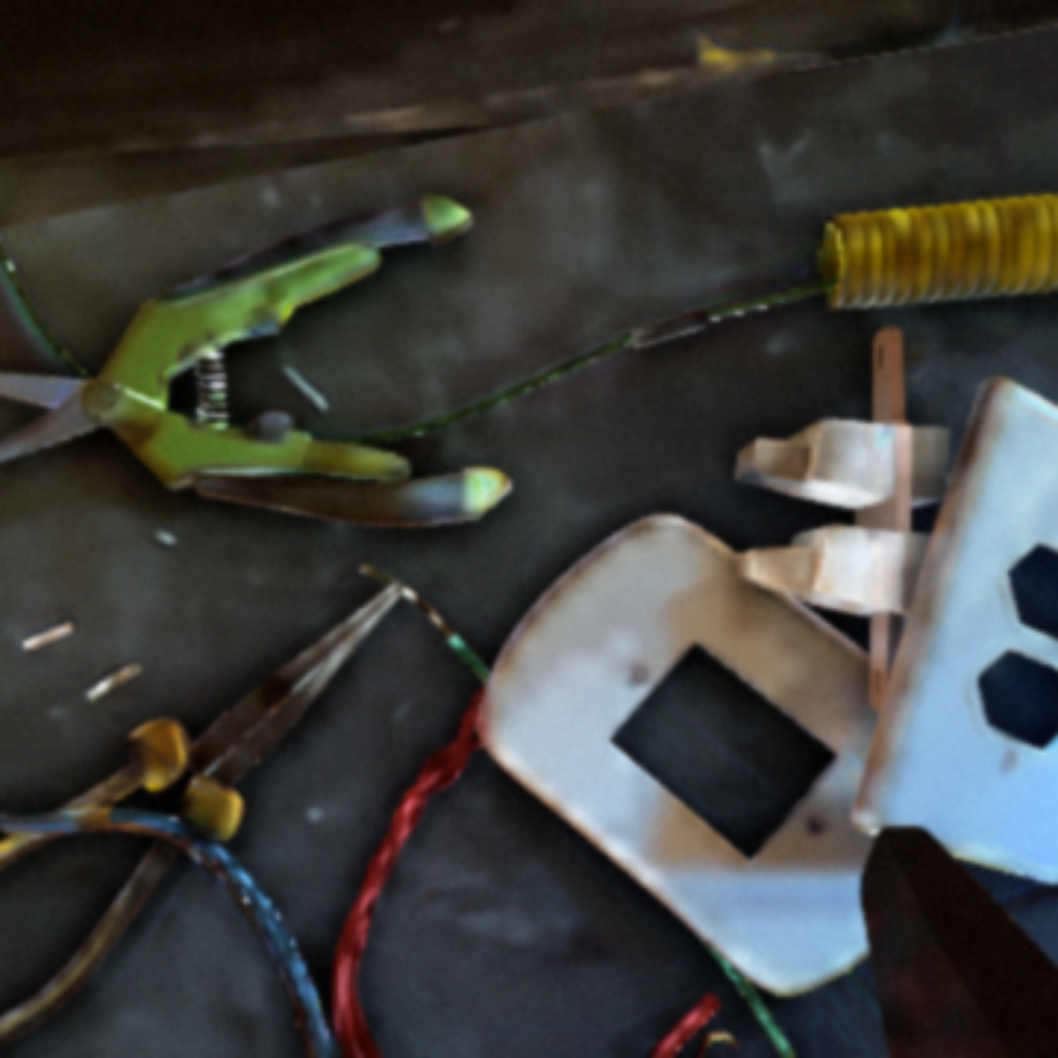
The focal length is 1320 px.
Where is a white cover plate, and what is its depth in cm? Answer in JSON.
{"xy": [627, 589], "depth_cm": 34.9}
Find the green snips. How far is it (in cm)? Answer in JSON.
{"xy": [192, 315], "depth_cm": 35.8}
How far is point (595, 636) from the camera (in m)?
0.35
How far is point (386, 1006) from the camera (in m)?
0.35
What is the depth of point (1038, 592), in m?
0.36
